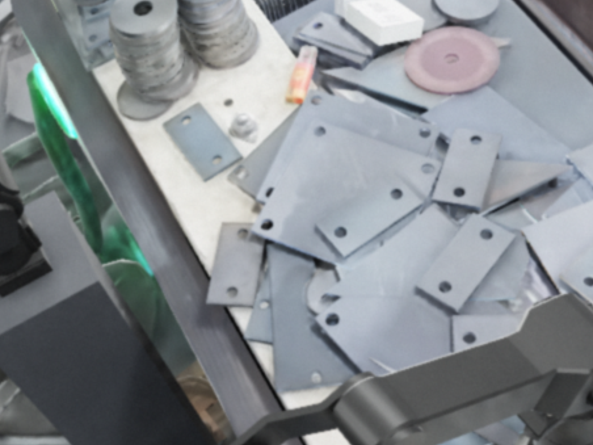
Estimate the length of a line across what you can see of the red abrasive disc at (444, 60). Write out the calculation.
Real span: about 10.5 cm
Opposite edges: (404, 60), (499, 60)
Span in pixels = 499 - 404 = 95 px
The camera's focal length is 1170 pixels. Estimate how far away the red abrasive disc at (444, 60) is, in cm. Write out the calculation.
Distance = focal length * real span / span in pixels = 1170 * 10.5 / 95 = 129.3 cm
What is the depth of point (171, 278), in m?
1.26
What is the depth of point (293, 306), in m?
1.16
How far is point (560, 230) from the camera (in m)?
1.15
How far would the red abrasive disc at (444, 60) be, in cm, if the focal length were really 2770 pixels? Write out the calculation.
Distance = focal length * real span / span in pixels = 2770 * 10.5 / 95 = 306.2 cm
